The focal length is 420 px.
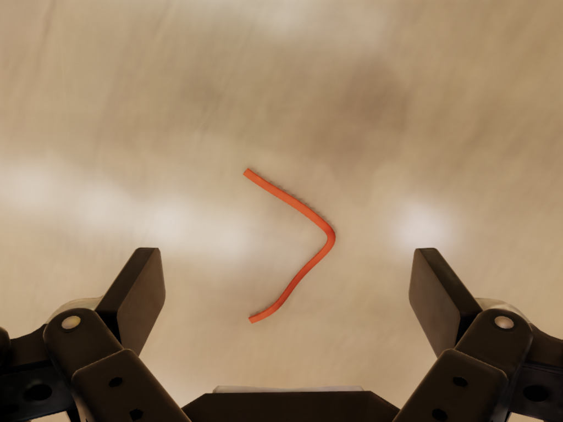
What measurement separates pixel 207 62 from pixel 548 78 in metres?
0.126

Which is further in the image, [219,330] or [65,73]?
[219,330]

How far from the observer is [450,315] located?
111mm

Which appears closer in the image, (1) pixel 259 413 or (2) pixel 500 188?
(1) pixel 259 413

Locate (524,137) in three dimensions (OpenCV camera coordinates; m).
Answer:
(0.095, -0.029, 0.164)

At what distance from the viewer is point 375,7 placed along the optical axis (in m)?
0.147

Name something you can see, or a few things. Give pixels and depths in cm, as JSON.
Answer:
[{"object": "small red string", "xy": [258, 182], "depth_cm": 17.0}]

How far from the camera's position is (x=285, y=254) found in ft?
0.607

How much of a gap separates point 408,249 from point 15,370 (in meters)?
0.147

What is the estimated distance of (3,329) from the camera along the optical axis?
9.5cm

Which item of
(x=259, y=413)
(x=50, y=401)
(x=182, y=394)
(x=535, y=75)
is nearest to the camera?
(x=259, y=413)

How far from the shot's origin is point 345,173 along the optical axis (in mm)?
171

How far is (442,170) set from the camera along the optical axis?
169mm

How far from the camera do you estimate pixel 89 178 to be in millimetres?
173

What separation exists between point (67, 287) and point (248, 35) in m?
0.138

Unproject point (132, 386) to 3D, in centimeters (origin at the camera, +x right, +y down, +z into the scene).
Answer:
(-2.6, 3.1, 7.4)

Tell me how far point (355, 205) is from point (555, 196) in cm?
8.1

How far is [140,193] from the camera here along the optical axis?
6.91 inches
